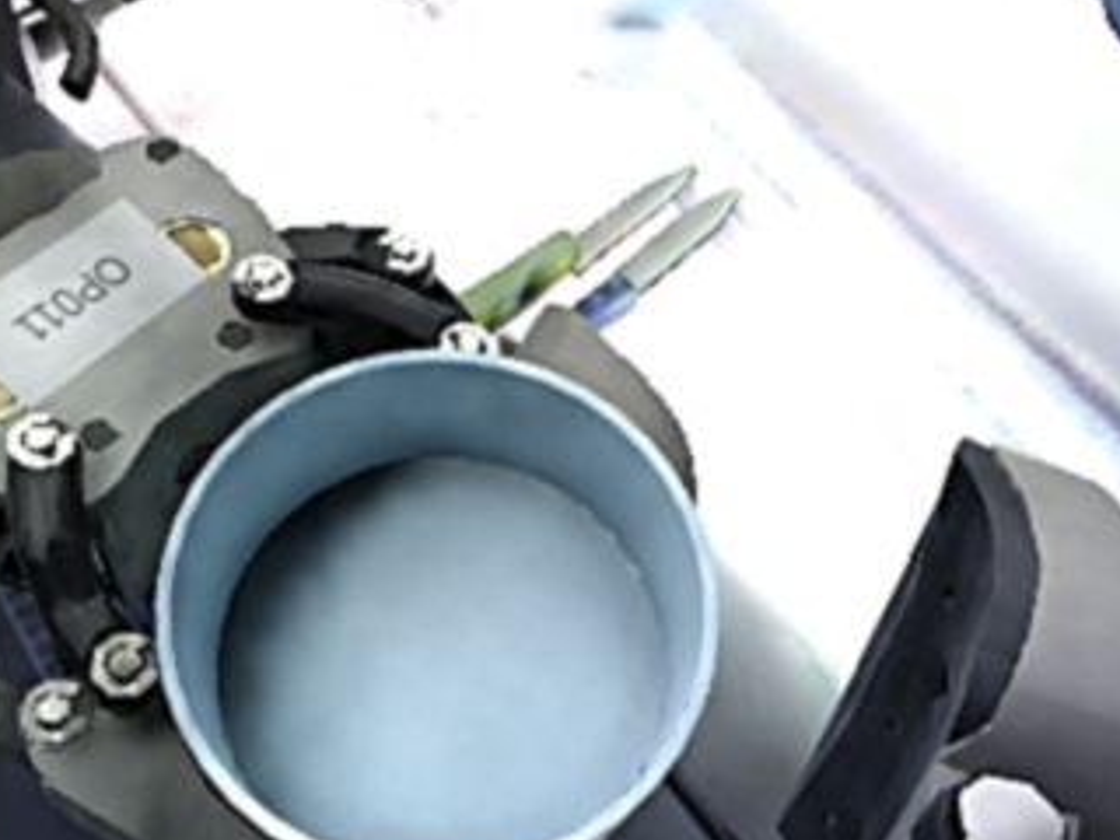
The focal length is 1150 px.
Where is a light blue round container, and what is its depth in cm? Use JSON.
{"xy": [463, 694], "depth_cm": 16.5}
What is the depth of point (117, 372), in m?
0.17
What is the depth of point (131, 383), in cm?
16.9
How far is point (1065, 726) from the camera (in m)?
0.08
